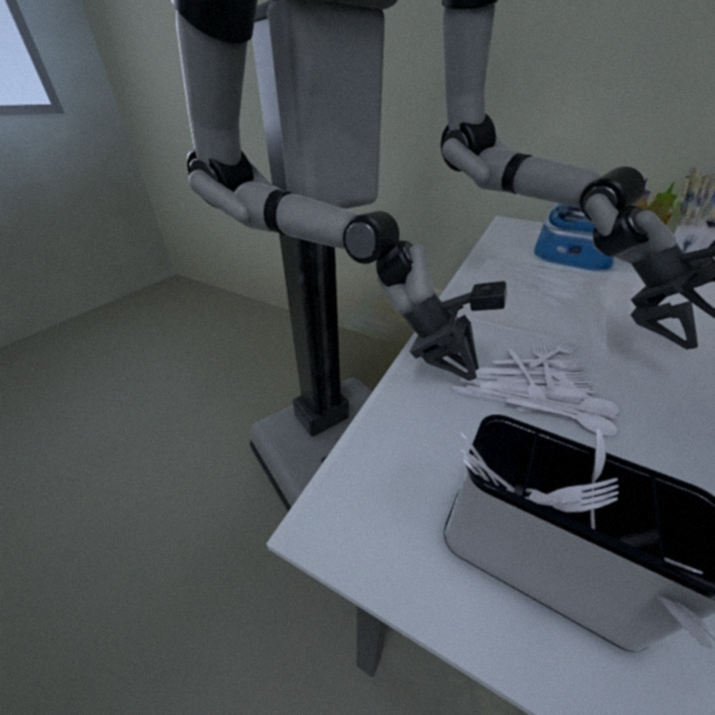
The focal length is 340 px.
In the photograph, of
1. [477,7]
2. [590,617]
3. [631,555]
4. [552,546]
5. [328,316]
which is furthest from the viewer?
[328,316]

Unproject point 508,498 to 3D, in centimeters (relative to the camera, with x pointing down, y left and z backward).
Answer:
(10.9, -11.7, -26.3)

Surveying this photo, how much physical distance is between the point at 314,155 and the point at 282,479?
0.863 metres

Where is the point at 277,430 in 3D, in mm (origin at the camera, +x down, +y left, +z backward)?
(251, 273, -1167)

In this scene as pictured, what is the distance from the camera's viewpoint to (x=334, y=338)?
966 mm

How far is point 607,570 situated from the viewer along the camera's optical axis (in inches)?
9.77

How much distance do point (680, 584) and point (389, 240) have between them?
423 millimetres

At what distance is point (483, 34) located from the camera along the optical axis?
534 millimetres

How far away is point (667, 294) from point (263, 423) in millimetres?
1094

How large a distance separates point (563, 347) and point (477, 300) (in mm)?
311

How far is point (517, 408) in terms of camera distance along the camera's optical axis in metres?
0.511

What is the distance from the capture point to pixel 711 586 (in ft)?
0.701

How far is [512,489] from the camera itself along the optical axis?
0.312 m

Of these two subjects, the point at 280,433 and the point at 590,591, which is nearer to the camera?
the point at 590,591

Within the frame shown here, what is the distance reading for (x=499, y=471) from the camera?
1.196 feet

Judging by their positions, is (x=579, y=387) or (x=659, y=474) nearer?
(x=659, y=474)

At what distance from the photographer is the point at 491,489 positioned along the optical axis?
0.878 ft
